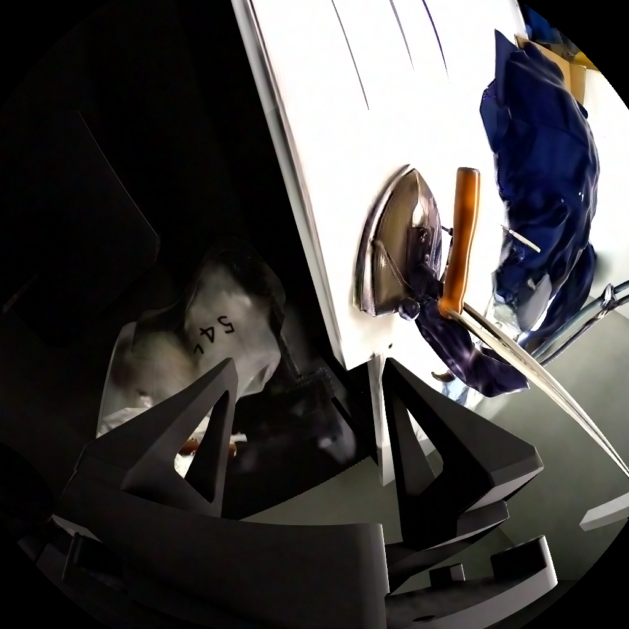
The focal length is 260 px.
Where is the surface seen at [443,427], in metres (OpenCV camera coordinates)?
(0.034, 0.030, 0.059)

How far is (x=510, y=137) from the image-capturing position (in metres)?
0.314

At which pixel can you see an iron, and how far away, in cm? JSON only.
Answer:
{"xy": [405, 236], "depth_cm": 31.3}

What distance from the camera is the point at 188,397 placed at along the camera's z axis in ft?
0.237

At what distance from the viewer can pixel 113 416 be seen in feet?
1.794

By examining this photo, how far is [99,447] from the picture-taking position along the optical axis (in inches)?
1.62

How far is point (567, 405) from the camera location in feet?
0.501

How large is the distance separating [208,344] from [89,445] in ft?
2.650

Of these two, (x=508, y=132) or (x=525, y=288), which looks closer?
(x=508, y=132)

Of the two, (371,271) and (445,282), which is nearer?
(445,282)

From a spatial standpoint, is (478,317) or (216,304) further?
(216,304)

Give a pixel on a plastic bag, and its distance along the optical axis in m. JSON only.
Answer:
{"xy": [239, 319], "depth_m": 0.867}

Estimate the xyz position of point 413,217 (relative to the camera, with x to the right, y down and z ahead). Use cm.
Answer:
(13.0, -12.7, 30.7)

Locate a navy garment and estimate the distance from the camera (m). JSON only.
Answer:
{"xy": [494, 97], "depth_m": 0.287}

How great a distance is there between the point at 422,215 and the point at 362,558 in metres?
0.363

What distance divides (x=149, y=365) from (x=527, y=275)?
1.158 meters

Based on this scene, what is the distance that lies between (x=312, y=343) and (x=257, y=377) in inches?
23.96

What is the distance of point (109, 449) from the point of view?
4.2 centimetres

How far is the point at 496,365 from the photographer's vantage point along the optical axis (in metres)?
0.303

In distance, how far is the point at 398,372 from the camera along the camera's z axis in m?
0.093
